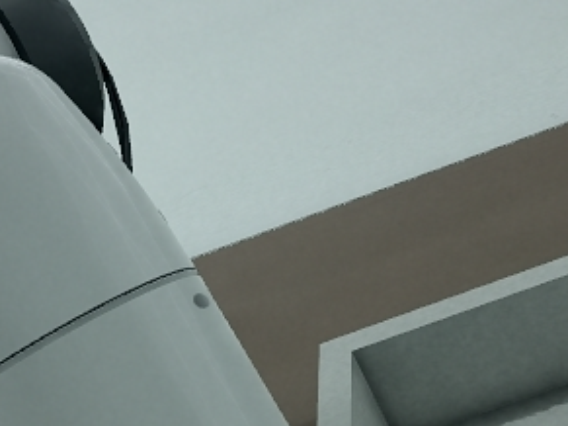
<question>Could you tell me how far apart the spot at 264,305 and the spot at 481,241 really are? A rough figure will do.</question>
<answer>0.2 metres.</answer>
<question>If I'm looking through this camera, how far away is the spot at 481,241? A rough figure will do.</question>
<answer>1.5 metres.</answer>
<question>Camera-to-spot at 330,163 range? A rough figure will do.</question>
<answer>1.7 metres.</answer>
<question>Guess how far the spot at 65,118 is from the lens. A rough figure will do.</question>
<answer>0.7 metres.</answer>
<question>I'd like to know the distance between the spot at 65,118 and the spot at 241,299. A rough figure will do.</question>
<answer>0.9 metres.</answer>
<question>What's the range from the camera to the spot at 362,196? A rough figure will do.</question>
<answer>1.6 metres.</answer>
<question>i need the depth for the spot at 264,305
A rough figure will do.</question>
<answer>1.6 metres.</answer>
